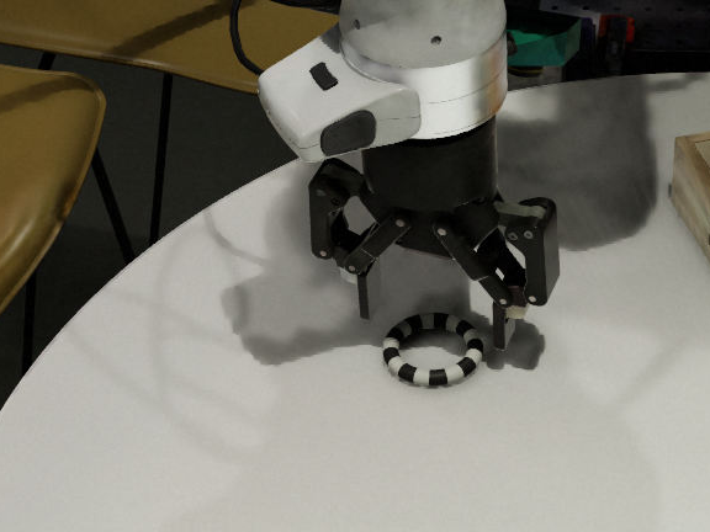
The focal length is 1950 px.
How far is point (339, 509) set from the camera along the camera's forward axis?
1.09 m

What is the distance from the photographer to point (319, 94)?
1.01m

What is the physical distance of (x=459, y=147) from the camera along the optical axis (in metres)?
1.04

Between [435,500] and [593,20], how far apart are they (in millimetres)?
614

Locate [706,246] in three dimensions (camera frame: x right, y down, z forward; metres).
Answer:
(0.222, -0.012, 1.228)

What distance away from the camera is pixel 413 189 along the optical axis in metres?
1.05

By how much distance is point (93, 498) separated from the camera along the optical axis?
1.10m

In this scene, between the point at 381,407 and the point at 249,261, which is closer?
the point at 381,407

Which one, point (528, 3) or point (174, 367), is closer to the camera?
point (174, 367)

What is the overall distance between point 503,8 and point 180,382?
31.6 cm

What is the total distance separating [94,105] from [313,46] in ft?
3.28

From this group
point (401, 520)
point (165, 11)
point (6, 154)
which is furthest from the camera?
point (165, 11)

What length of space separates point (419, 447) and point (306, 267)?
0.18 metres

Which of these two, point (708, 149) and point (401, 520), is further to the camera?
point (708, 149)

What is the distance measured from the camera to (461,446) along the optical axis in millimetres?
1120

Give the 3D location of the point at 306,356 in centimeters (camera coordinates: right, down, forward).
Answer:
(-3.0, 5.5, 118.5)

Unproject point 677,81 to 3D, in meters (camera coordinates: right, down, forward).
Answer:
(0.230, -0.131, 1.386)

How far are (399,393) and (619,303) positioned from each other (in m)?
0.16

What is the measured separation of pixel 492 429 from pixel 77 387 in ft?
0.83

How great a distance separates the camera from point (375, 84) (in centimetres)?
100.6

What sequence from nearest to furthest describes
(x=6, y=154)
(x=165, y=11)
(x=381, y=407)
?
(x=381, y=407), (x=6, y=154), (x=165, y=11)

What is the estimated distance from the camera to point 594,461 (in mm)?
1105

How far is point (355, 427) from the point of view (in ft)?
3.73
